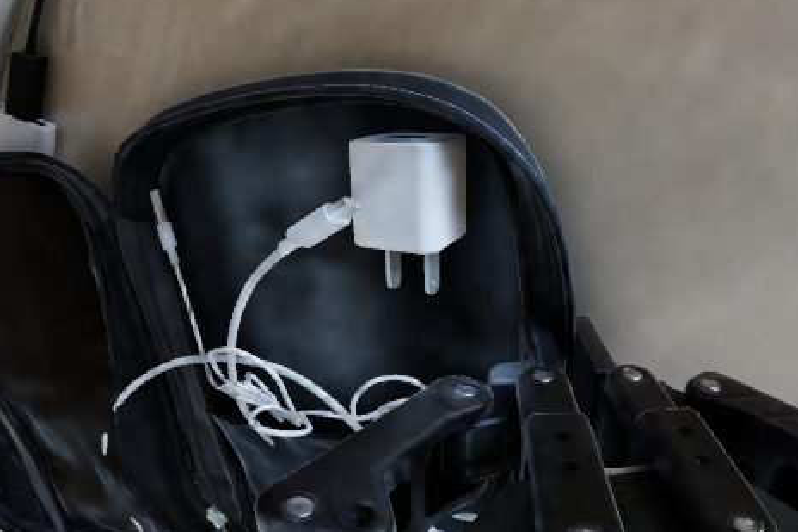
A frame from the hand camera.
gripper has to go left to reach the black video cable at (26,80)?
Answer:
yes
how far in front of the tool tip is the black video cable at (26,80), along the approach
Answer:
2 in
